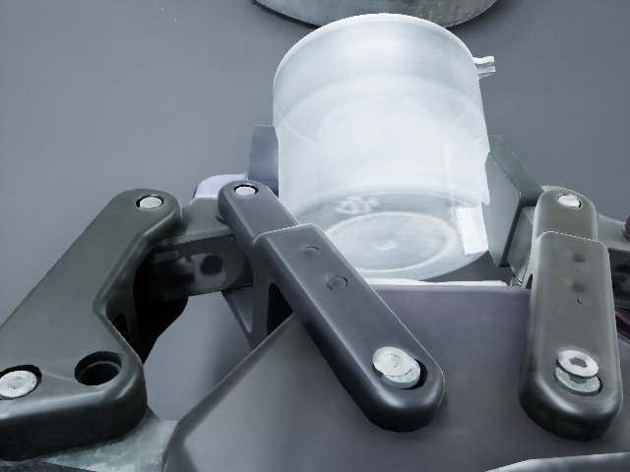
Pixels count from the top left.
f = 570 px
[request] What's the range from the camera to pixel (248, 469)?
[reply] 67mm
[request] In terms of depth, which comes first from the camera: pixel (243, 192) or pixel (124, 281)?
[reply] Pixel (124, 281)
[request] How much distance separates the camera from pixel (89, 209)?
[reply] 184mm
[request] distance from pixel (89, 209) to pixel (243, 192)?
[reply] 88mm
